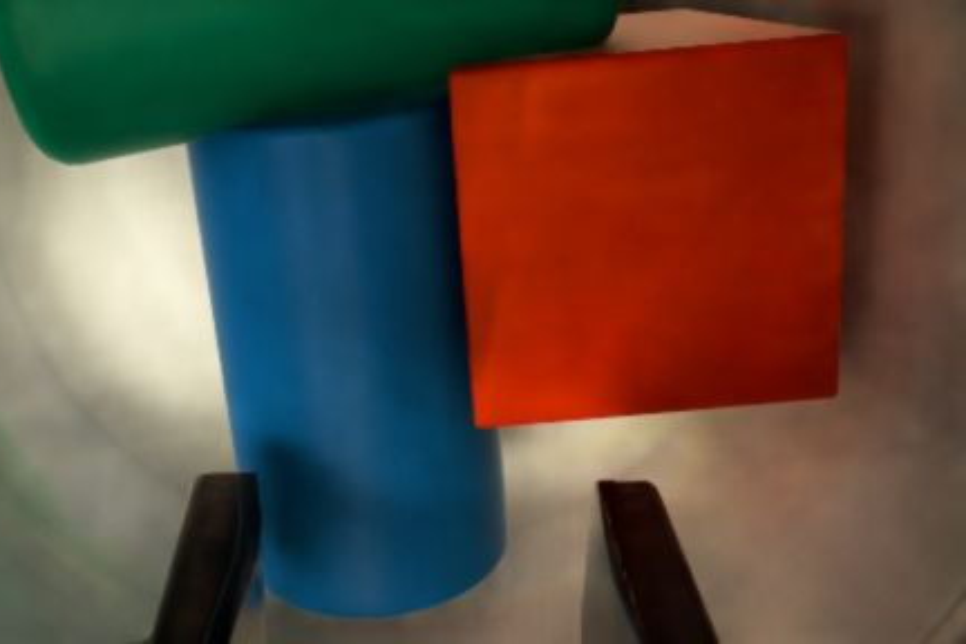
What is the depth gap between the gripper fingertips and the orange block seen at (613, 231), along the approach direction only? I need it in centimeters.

0.9 cm

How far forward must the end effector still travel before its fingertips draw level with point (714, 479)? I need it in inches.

1.0 in

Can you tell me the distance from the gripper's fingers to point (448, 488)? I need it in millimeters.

8 mm

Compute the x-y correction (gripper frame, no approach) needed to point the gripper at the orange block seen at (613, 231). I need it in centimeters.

right 2.0 cm, up 3.3 cm

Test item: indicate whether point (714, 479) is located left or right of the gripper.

right

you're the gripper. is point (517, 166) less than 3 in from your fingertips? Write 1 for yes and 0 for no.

1

